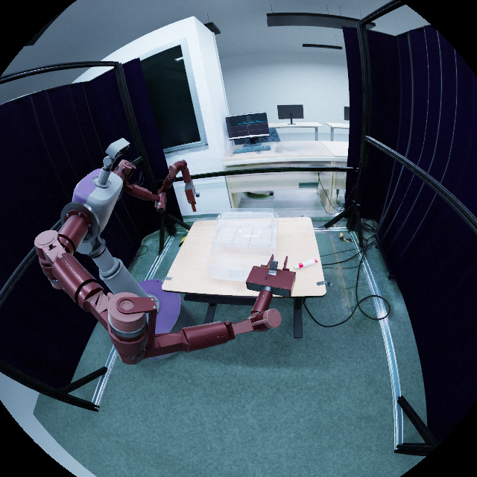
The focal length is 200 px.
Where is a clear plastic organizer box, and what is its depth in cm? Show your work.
Position in the image: (245, 241)
Opposite edges: (211, 240), (275, 246)
Size in the image = √((275 − 211)² + (246 − 240)²) = 64 px
Real size ≈ 30.5 cm
Distance from the camera = focal length × real size / size in the image = 200 × 30.5 / 64 = 95.3 cm
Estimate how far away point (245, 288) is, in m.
0.877
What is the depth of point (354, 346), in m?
1.051
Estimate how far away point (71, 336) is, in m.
1.124
